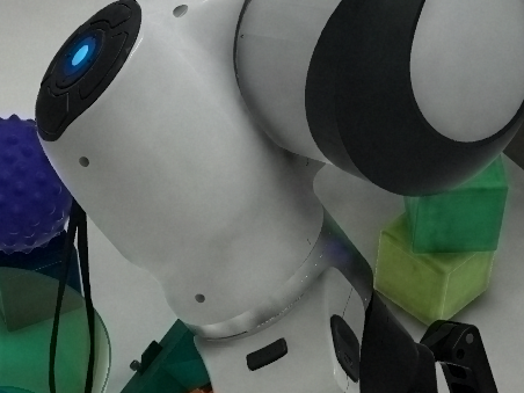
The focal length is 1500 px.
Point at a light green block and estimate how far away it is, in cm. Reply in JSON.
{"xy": [432, 275], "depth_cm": 95.0}
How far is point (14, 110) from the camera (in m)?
1.138
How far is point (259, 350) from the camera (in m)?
0.684
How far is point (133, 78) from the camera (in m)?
0.627
